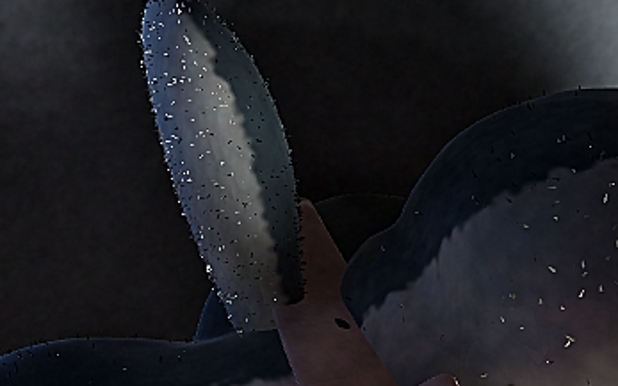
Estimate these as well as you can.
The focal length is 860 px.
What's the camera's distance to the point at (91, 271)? 8.3 inches
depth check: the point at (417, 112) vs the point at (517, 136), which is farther the point at (417, 112)
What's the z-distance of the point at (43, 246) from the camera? 8.1 inches
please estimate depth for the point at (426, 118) 8.5 inches
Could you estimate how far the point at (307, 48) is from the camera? 8.0 inches
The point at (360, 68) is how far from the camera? 8.2 inches
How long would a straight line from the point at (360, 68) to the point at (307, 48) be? 0.6 inches
